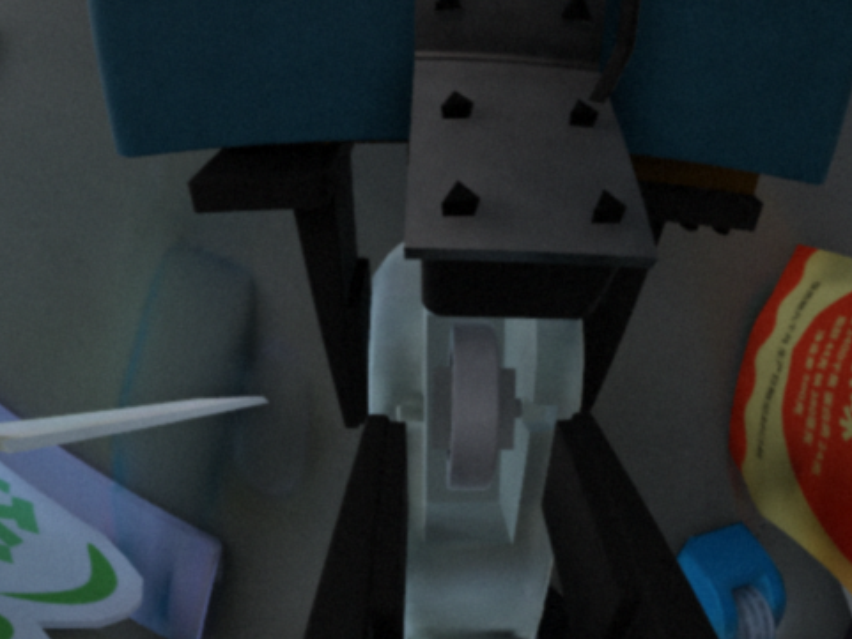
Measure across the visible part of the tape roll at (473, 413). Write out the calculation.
Real size ≈ 3.7 cm
Opposite edges: (472, 490), (475, 320)
Size in the image = √((475 - 472)² + (490 - 320)²) = 170 px
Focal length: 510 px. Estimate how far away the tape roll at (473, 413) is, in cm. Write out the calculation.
Depth = focal length · real size / size in the image = 510 · 3.7 / 170 = 11.1 cm
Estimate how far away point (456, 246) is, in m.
0.050
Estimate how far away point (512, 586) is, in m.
0.122
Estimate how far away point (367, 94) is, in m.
0.070
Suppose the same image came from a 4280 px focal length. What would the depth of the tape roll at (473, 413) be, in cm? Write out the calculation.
Depth = focal length · real size / size in the image = 4280 · 3.7 / 170 = 93.2 cm
